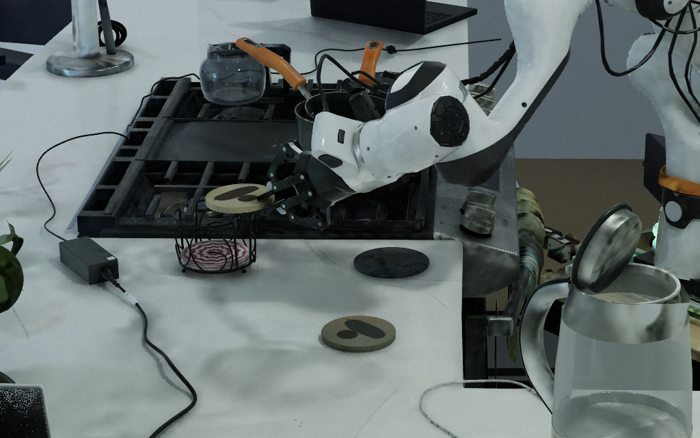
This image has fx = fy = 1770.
[INFO] closer to camera (the dark grey disc near <374, 263> vs the glass electric kettle near <638, 332>): glass electric kettle
[INFO] further back: the dark pot near <254, 50> or the coaster near <342, 330>: dark pot
[INFO] point <678, 170> or point <429, 315> farther away: point <678, 170>
[INFO] farther target (point <440, 141>, point <83, 169>): point <83, 169>
[INFO] camera-to-point <86, 395> distance (metres): 2.2
